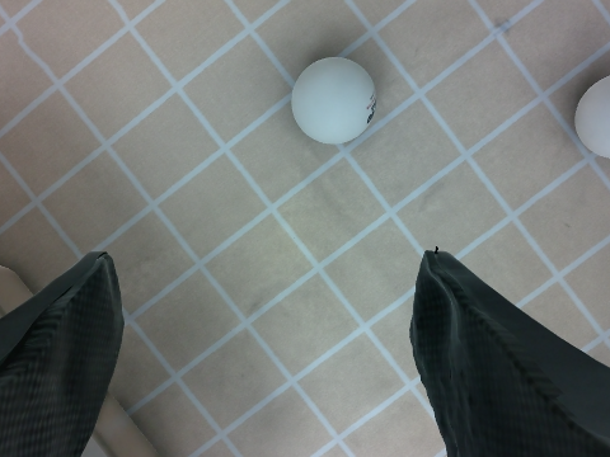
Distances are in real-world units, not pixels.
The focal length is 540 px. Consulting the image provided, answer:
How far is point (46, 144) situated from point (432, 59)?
20.4 centimetres

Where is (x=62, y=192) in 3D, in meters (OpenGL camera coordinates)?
(-0.127, 0.019, -0.277)

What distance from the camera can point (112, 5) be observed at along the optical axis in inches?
10.68

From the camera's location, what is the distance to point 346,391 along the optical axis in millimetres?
285

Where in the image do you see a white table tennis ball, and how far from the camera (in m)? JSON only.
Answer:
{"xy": [322, 102], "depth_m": 0.238}

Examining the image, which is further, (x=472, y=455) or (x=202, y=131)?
(x=202, y=131)

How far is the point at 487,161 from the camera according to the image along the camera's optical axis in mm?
278

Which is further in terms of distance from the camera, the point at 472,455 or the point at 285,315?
the point at 285,315

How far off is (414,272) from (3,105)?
0.232 metres

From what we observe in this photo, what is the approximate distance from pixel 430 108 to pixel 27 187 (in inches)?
8.41

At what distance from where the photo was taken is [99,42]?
0.272 meters

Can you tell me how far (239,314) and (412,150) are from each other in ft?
0.406

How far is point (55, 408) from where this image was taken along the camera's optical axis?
0.085m

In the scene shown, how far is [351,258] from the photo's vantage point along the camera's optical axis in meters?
0.280

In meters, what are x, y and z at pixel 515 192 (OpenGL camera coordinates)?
(0.108, 0.019, -0.280)

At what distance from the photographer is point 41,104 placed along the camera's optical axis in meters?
0.274

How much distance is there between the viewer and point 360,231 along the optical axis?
0.917ft

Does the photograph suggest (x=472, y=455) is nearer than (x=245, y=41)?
Yes
